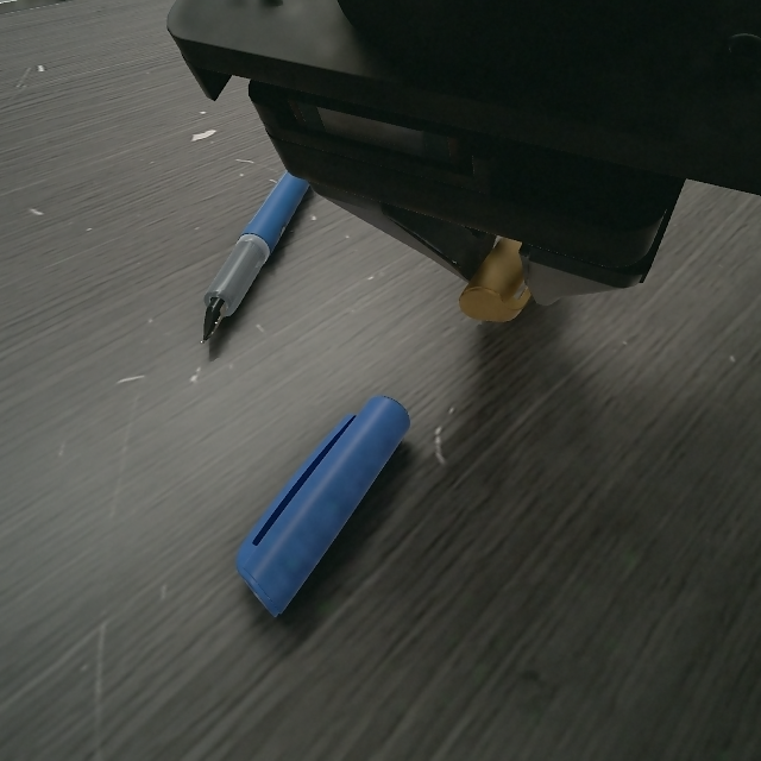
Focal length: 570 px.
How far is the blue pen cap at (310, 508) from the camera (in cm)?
13.5
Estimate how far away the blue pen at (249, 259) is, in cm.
19.0
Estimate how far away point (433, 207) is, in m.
0.10
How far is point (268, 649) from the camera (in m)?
0.12
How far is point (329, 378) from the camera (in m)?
0.17
